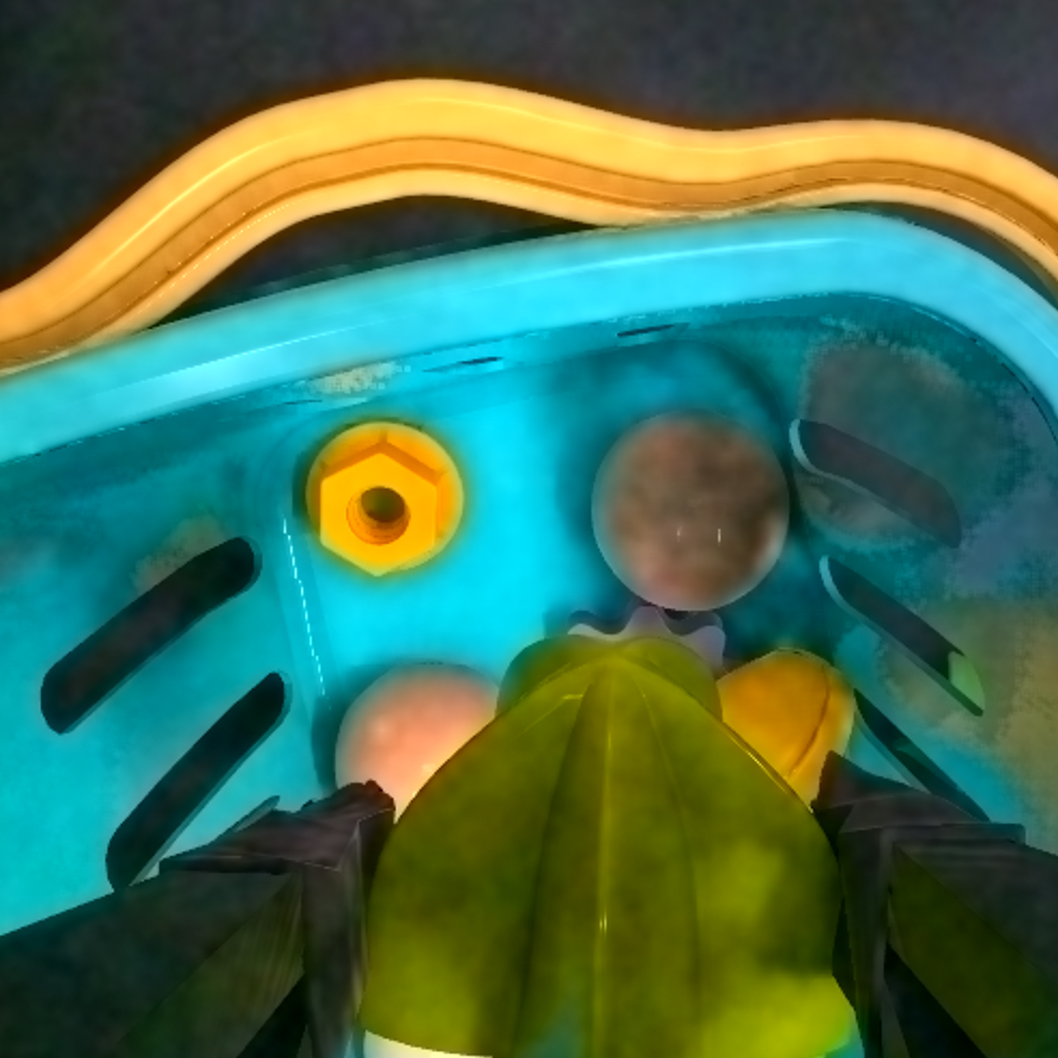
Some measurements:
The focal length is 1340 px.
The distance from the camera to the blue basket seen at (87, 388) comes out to 0.161 m.
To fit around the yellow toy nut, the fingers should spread 0.034 m.
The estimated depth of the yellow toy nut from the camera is 0.284 m.
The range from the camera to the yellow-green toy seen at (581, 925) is 0.116 m.
